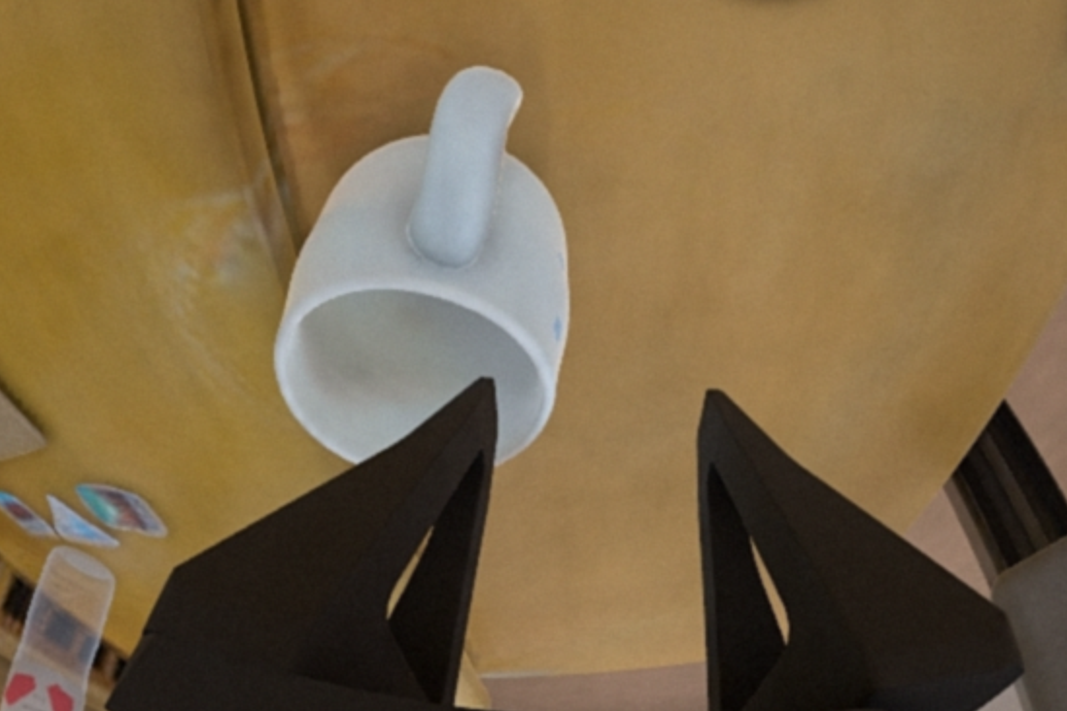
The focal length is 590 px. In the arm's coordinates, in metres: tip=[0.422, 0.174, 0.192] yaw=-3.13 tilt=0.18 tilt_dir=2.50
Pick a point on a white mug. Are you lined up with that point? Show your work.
White mug: at (426, 239)
Going straight down, the gripper lands at: (561, 139)
Error right in the image ≈ -0.038 m
Error up in the image ≈ 0.013 m (as if seen from straight overhead; perspective puts the point's pixel below the landing spot)
Image right, in the arm's axes = (cos(yaw), sin(yaw)) = (cos(-3.13), sin(-3.13)) = (-1.000, -0.012)
Image up, in the arm's axes = (-sin(yaw), cos(yaw)) = (0.012, -1.000)
Move = error right * image right + error up * image up = -0.038 * (-1.000, -0.012) + 0.013 * (0.012, -1.000) = (0.038, -0.013) m
Target = tip + move = (0.422, 0.174) + (0.038, -0.013) = (0.460, 0.161) m
Length of the move = sqrt(0.038^2 + (-0.013)^2) = 0.040 m
Lined up (within 0.02 m)? 0.040 >= 0.02, so no
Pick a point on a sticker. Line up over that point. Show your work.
Sticker: at (100, 498)
Going straight down, the gripper lands at: (561, 139)
Error right in the image ≈ -0.296 m
Error up in the image ≈ -0.173 m
Image right, in the arm's axes = (cos(yaw), sin(yaw)) = (cos(-3.13), sin(-3.13)) = (-1.000, -0.012)
Image up, in the arm's axes = (-sin(yaw), cos(yaw)) = (0.012, -1.000)
Move = error right * image right + error up * image up = -0.296 * (-1.000, -0.012) + (-0.173) * (0.012, -1.000) = (0.294, 0.177) m
Target = tip + move = (0.422, 0.174) + (0.294, 0.177) = (0.716, 0.351) m
Length of the move = sqrt(0.294^2 + 0.177^2) = 0.343 m
Lined up before moving (within 0.02 m)? 0.343 >= 0.02, so no
